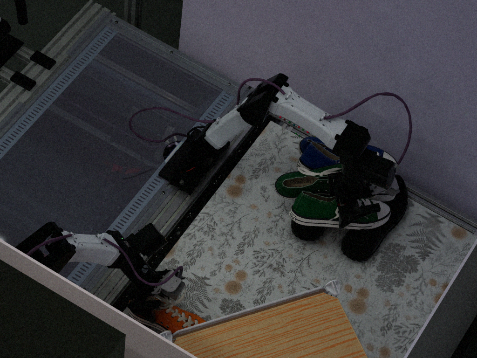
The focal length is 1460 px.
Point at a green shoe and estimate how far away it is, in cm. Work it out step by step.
Position in the image: (318, 214)
Opposite edges: (313, 226), (318, 194)
Size in the image = √((318 − 313)² + (226 − 194)²) = 32 px
True size ≈ 7.8 cm
Depth = focal length × true size / size in the image = 1460 × 7.8 / 32 = 355.9 cm
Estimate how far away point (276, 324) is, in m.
3.228
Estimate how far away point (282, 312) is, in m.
3.247
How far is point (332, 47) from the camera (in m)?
3.713
